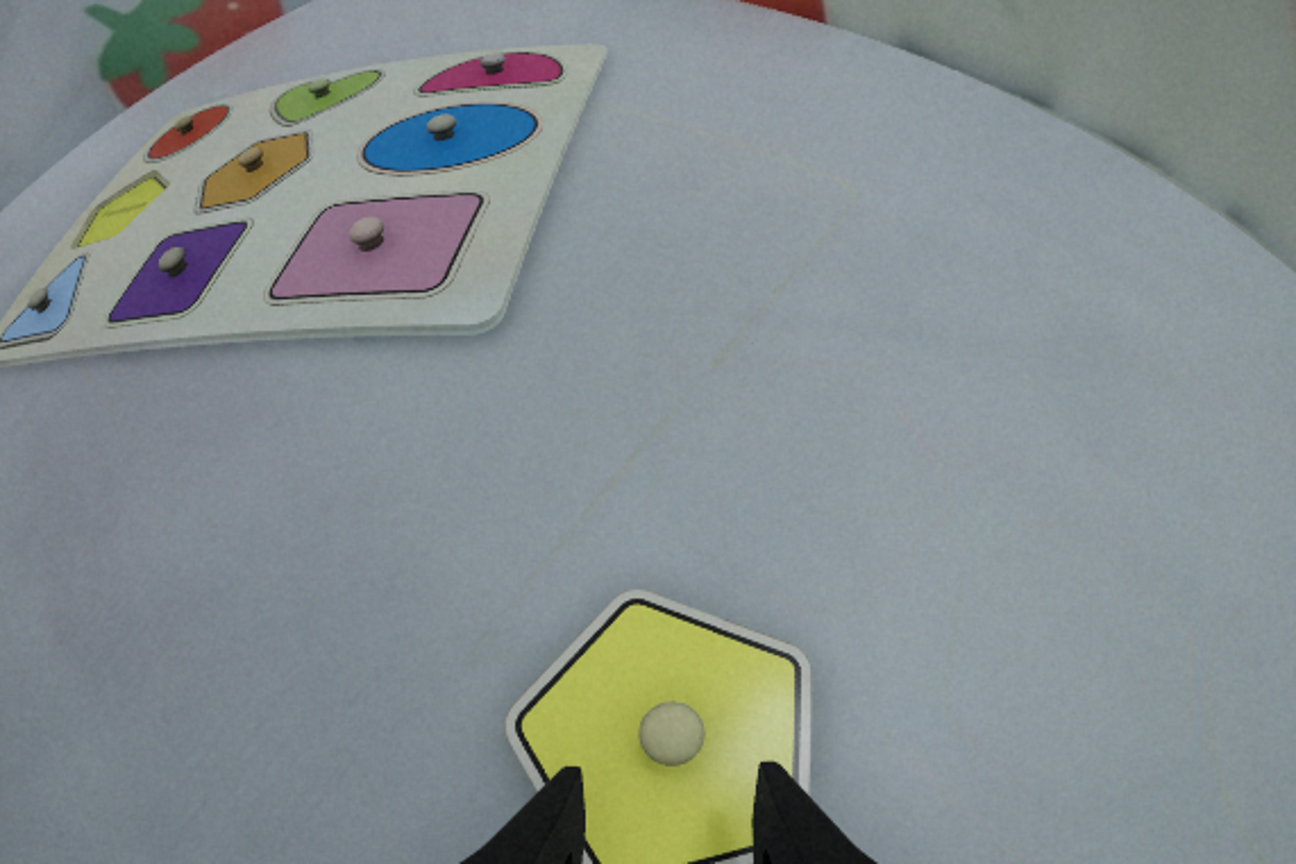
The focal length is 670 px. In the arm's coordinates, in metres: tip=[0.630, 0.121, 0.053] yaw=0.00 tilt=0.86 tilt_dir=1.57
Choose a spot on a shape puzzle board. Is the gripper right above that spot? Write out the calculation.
Shape puzzle board: at (477, 291)
Going straight down, the gripper lands at: (668, 804)
Gap right in the image ≈ -0.065 m
Gap up in the image ≈ 0.147 m
Image right, in the arm's axes = (cos(yaw), sin(yaw)) = (cos(0.00), sin(0.00)) = (1.000, 0.000)
Image up, in the arm's axes = (-sin(yaw), cos(yaw)) = (0.000, 1.000)
Move = gap right · image right + gap up · image up = -0.065 · (1.000, 0.000) + 0.147 · (0.000, 1.000) = (-0.065, 0.147) m
Goal = tip + move = (0.630, 0.121) + (-0.065, 0.147) = (0.565, 0.268) m
Length of the move = √((-0.065)² + 0.147²) = 0.161 m
Lined up (within 0.02 m)? 0.161 ≥ 0.02, so no
